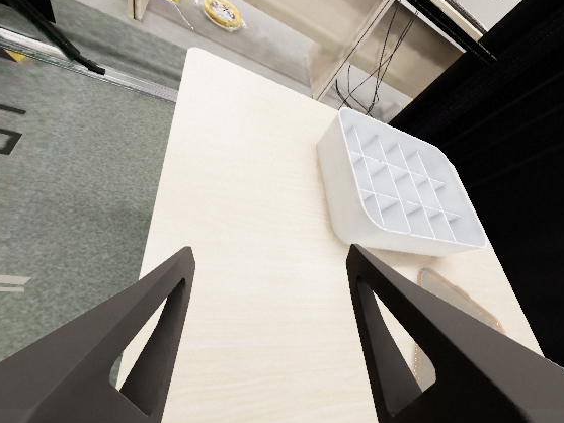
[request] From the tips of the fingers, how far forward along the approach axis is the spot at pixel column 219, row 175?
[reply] approx. 22 cm
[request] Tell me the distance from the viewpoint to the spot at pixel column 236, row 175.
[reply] approx. 35 cm
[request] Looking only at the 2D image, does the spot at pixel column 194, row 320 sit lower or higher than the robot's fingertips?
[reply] lower
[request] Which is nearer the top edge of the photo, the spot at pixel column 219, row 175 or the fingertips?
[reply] the spot at pixel column 219, row 175
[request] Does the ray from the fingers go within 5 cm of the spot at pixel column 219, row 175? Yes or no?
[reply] no
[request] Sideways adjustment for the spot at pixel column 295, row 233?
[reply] right 4 cm
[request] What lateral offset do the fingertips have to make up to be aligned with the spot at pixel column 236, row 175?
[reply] left 5 cm
